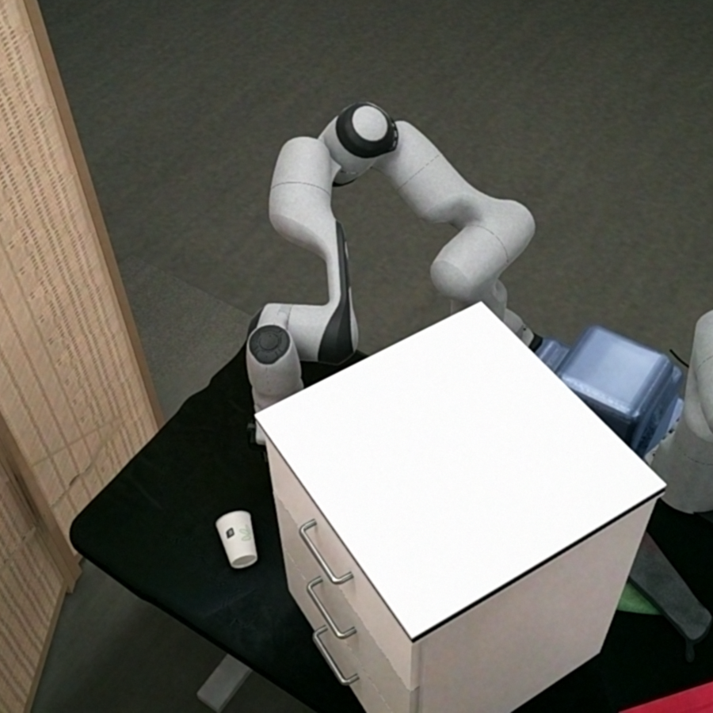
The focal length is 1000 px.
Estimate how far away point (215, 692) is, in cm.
245.3
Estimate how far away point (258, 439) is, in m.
1.69
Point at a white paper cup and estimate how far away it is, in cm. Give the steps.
Pixel: (230, 533)
Edges: (231, 512), (241, 568)
Span in the image = √((241 - 231)² + (568 - 512)²) = 57 px
True span ≈ 10.4 cm
Distance from the camera = focal length · true span / span in the image = 1000 · 10.4 / 57 = 182.5 cm
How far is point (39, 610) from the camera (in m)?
2.46
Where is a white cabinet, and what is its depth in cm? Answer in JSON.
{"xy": [485, 596], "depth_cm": 122.3}
